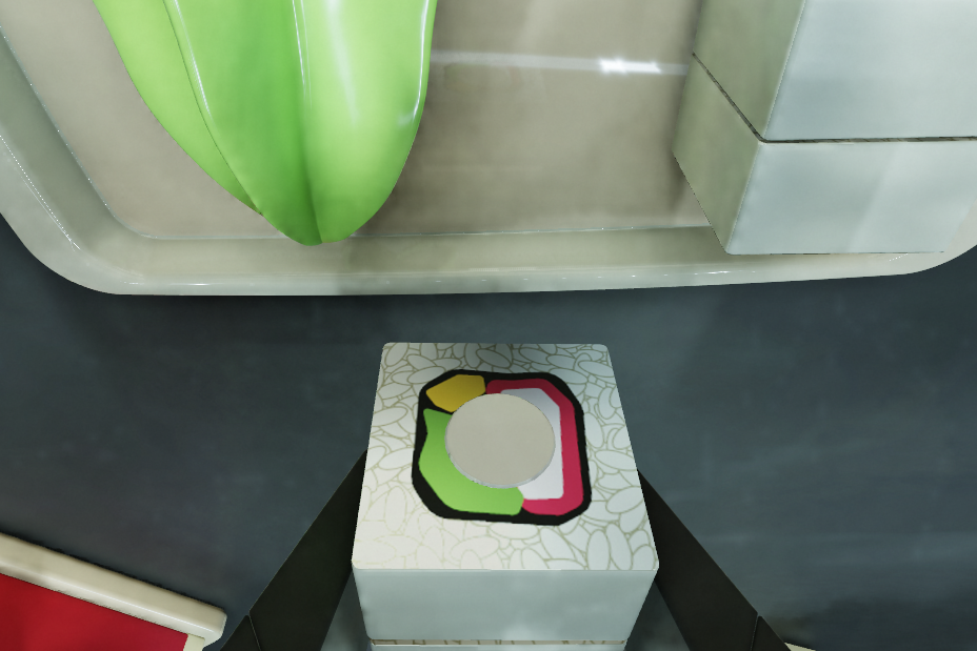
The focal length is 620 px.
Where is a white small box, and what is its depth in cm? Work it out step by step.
Position in the image: (496, 443)
Edge pixels: (362, 491), (641, 491)
Apparent size = 641 − 362 = 279 px
Real size ≈ 3.7 cm
Depth = focal length × real size / apparent size = 620 × 3.7 / 279 = 8.2 cm
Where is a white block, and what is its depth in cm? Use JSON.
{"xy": [885, 70], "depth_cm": 8.5}
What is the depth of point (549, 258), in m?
0.146
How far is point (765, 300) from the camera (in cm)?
16.6
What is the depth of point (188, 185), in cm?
14.0
